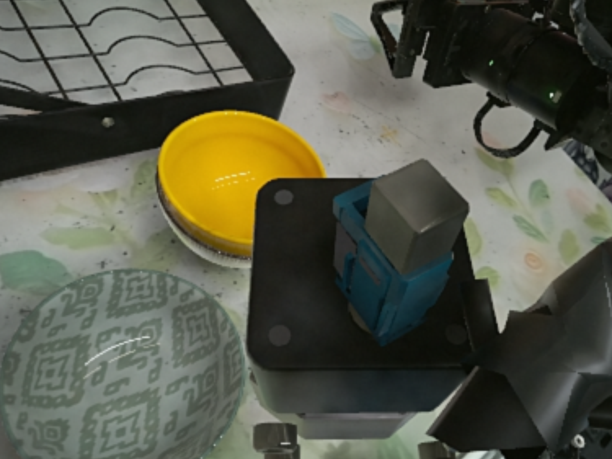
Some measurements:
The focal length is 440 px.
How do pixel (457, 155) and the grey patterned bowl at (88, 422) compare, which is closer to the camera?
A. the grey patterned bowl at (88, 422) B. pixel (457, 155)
A
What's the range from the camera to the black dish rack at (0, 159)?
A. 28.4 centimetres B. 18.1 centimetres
A
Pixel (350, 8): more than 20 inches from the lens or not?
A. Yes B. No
A
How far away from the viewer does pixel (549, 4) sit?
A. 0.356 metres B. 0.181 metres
A
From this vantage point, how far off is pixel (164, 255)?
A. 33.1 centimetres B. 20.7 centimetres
A
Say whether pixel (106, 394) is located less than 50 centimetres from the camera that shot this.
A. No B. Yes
B
